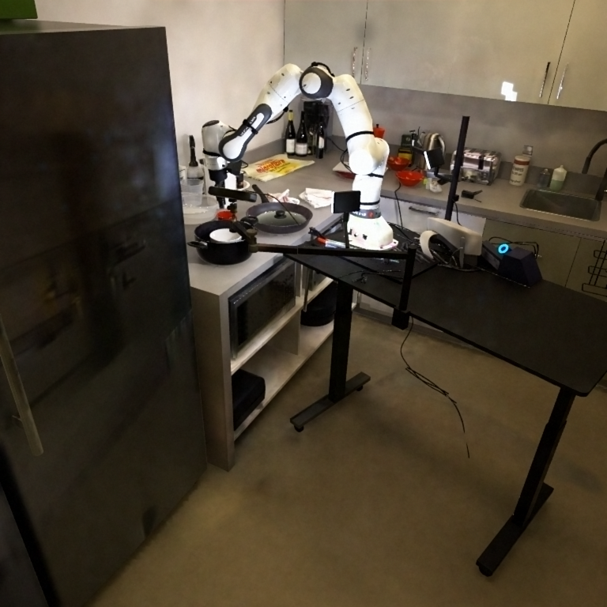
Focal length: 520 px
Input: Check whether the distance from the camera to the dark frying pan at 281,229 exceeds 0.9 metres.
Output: yes
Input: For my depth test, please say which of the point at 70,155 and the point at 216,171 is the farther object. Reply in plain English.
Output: Comparing how far the point at 70,155 and the point at 216,171 are from the camera, the farther is the point at 216,171.
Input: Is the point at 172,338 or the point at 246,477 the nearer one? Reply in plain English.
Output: Out of the point at 172,338 and the point at 246,477, closest to the camera is the point at 172,338.
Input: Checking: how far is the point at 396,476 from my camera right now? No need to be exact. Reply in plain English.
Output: The point at 396,476 has a depth from the camera of 2.4 metres.
